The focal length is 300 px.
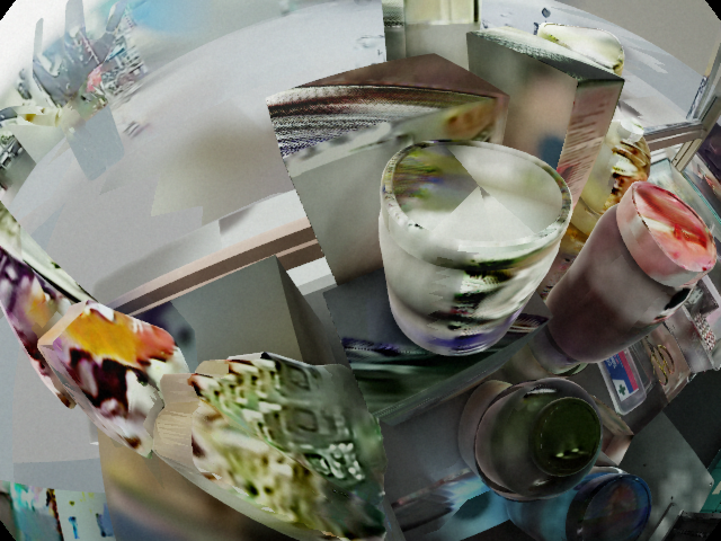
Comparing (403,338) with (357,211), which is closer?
(357,211)

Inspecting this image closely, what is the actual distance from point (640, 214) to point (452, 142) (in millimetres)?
147

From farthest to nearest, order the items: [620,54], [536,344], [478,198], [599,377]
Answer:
1. [599,377]
2. [536,344]
3. [620,54]
4. [478,198]

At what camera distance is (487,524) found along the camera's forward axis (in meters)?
0.322

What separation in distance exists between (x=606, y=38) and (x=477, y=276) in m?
0.301

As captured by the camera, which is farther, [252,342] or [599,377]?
[599,377]

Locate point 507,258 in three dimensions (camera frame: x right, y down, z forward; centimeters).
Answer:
(5.9, -0.5, 11.2)

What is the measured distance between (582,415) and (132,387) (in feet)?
1.251

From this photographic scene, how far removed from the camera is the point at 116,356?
18.9 cm

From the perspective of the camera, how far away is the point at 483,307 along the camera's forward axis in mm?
150

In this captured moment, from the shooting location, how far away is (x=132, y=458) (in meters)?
0.239

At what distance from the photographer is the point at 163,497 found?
8.42 inches

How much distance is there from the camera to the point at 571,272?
0.777ft

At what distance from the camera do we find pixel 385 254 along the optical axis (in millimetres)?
161

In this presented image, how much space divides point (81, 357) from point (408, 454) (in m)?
0.445

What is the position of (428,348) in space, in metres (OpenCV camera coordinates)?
(0.050, 0.058, 0.214)

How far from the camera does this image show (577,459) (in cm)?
17.3
